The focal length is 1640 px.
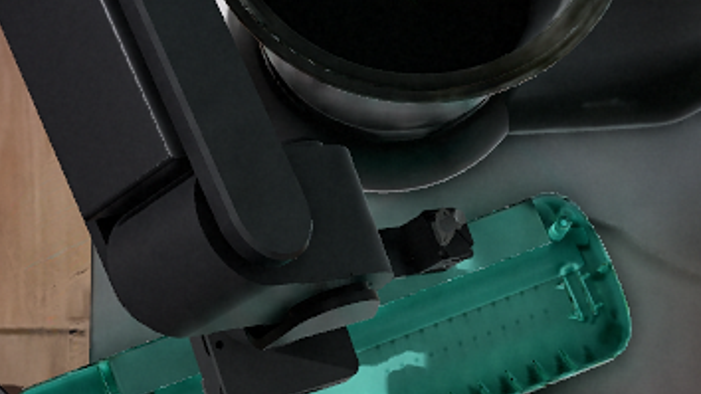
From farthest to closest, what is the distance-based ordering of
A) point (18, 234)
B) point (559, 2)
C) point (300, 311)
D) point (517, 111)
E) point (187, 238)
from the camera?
point (18, 234)
point (517, 111)
point (559, 2)
point (300, 311)
point (187, 238)

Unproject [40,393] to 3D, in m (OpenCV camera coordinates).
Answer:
(-0.164, 0.104, 0.865)

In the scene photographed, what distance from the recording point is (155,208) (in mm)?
630

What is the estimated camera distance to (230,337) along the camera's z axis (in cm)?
74.8

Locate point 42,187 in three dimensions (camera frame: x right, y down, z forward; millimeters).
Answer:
(-363, -12, 1923)

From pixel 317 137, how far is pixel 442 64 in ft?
0.28

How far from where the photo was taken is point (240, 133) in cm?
62.5

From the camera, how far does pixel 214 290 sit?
0.62 metres

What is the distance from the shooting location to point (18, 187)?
6.303 feet

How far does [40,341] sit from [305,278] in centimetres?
129.1

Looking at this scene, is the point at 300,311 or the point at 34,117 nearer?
the point at 300,311

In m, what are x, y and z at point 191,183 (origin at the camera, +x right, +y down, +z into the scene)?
(-0.060, -0.005, 0.616)

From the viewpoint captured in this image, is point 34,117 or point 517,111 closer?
point 517,111

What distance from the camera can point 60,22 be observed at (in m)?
0.64

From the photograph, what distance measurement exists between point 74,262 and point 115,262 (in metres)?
1.28

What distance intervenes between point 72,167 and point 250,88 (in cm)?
7.8

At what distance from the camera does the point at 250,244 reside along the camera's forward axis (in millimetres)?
606

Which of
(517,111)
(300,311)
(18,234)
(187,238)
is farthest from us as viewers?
(18,234)

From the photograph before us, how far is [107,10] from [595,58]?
1.106 feet

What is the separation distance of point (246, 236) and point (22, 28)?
0.13 m

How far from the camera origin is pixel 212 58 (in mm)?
632

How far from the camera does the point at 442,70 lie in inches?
33.45
